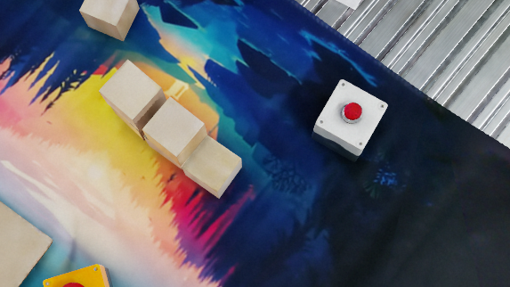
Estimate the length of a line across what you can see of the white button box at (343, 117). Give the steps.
True span: about 7.2 cm
Endpoints: (325, 107), (371, 133)
Apparent span = sqrt((371 - 325)^2 + (133 - 107)^2) = 53 px
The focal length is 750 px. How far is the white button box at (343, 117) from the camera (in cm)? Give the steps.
Distance from the camera = focal length * true span / apparent span = 750 * 7.2 / 53 = 101.9 cm
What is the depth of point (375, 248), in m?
1.057
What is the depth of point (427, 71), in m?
1.102
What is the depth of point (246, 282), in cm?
105.1
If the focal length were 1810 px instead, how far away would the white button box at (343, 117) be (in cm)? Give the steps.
Distance from the camera = focal length * true span / apparent span = 1810 * 7.2 / 53 = 245.9 cm
